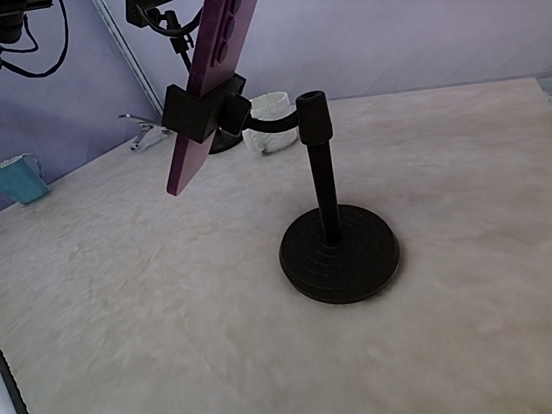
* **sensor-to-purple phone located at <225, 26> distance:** 11 centimeters
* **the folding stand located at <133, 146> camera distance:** 70 centimeters
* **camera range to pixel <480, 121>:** 34 centimeters
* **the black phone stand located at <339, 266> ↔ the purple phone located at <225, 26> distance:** 18 centimeters
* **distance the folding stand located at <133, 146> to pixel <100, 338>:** 62 centimeters
